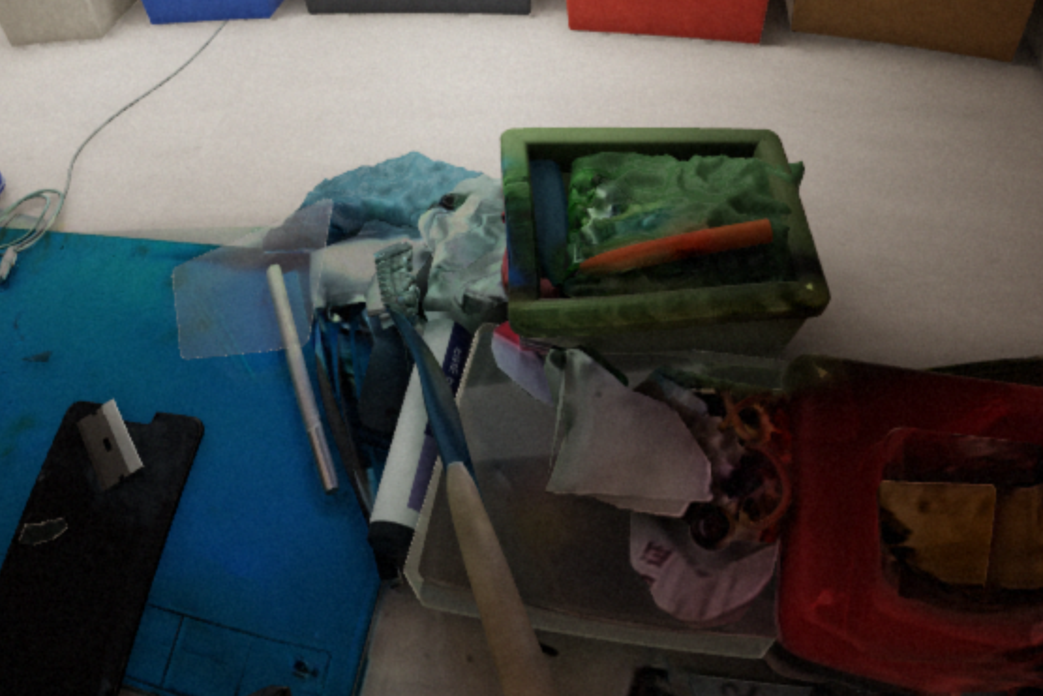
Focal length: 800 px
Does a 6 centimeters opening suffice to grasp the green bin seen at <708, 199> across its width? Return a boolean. false
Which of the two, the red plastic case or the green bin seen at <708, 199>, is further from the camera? the green bin
